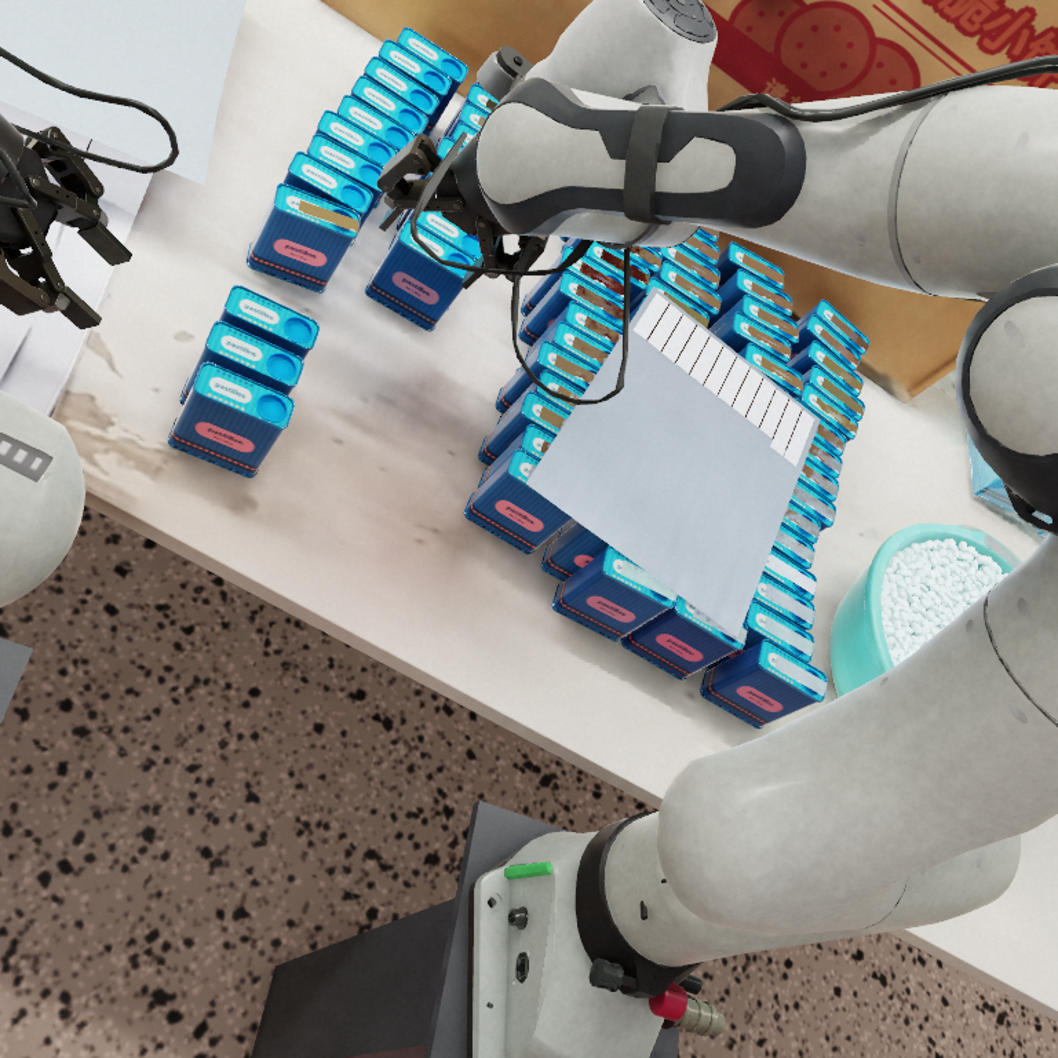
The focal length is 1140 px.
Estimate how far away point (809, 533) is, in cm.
121.7
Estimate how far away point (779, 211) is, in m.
0.626
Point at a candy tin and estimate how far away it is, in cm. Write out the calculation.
Position in the image: (310, 243)
Endpoints: (261, 223), (344, 256)
Size in pixels = √((344 - 261)² + (256 - 223)²) = 89 px
Actual size ≈ 8.3 cm
Distance = focal length · actual size / size in pixels = 1140 · 8.3 / 89 = 106.3 cm
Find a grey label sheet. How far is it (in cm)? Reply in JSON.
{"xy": [728, 460], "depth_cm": 119.0}
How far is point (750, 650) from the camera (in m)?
1.119
